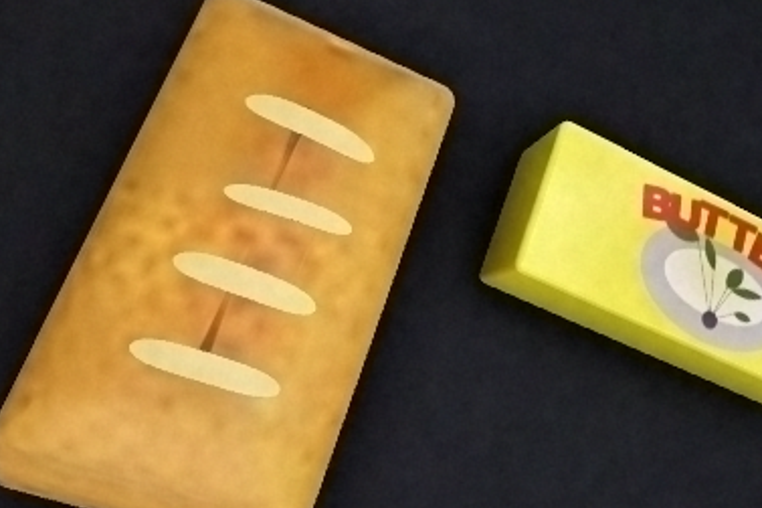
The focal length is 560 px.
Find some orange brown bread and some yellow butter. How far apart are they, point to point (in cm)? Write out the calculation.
Orange brown bread: at (290, 195), depth ≈ 8.7 cm
Yellow butter: at (568, 207), depth ≈ 11.2 cm
Difference across the image ≈ 5.0 cm
Depth difference = 11.2 − 8.7 = 2.5 cm
Distance = √(difference across the image² + depth difference²) = √(5.0² + 2.5²) = 5.6 cm
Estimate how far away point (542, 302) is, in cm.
12.3
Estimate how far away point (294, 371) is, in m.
0.085
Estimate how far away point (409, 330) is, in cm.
12.2
